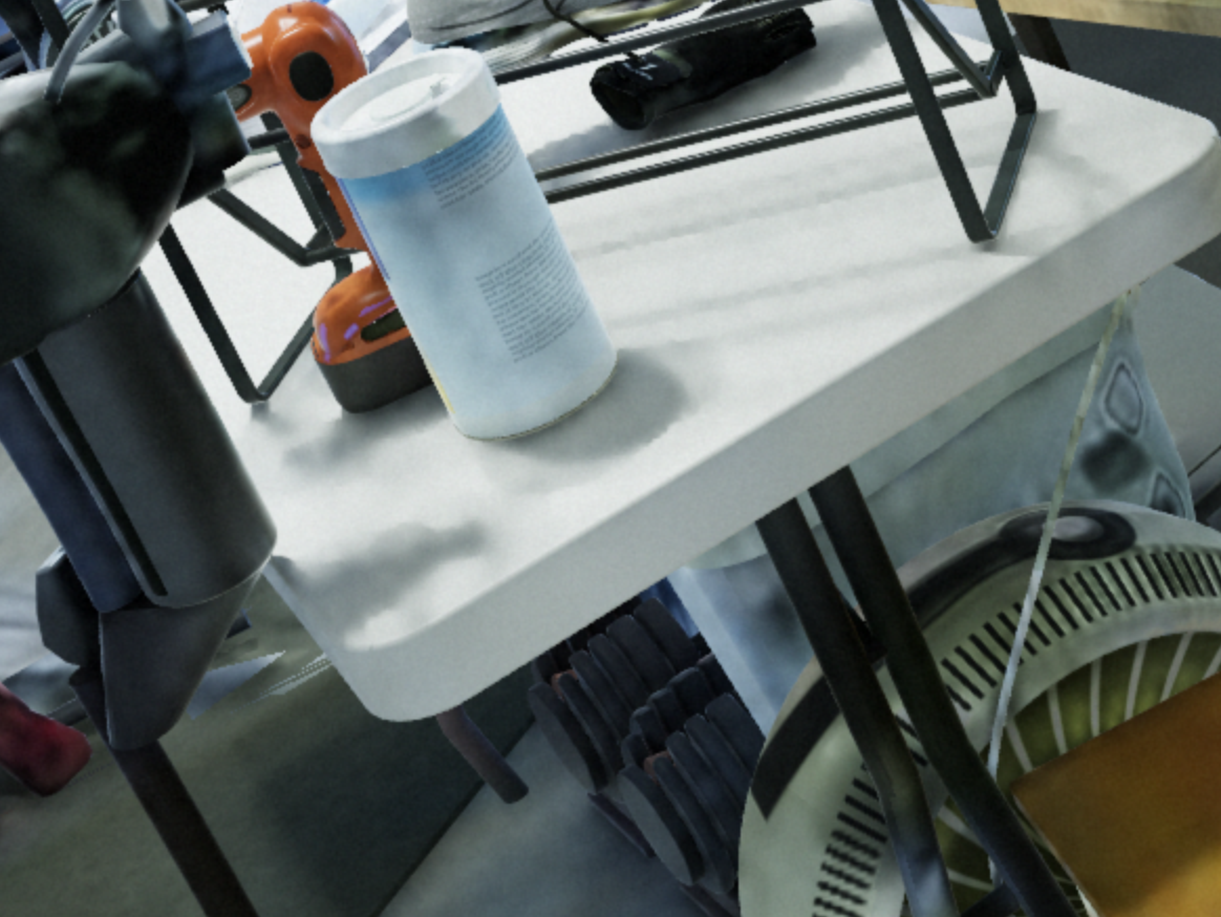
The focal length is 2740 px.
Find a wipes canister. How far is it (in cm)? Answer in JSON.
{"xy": [485, 317], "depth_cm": 160.3}
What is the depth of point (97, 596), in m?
1.590
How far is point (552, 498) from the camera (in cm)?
155.4
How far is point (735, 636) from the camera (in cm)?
210.4
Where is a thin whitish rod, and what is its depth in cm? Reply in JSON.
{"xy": [999, 729], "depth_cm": 179.1}
